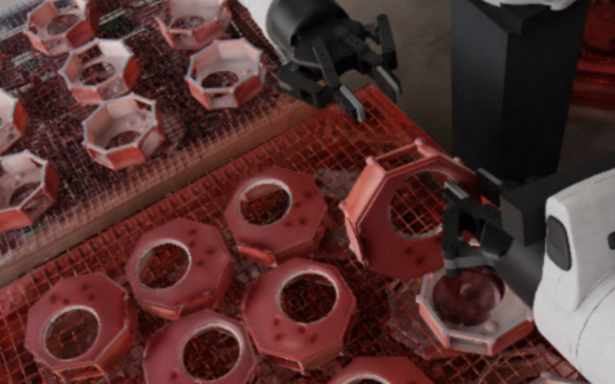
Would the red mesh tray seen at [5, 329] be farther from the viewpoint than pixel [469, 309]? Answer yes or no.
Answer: Yes.
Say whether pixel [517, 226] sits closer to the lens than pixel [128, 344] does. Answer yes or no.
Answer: Yes.
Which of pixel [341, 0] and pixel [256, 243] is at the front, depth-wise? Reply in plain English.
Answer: The nearer to the camera, of pixel [341, 0] and pixel [256, 243], is pixel [256, 243].
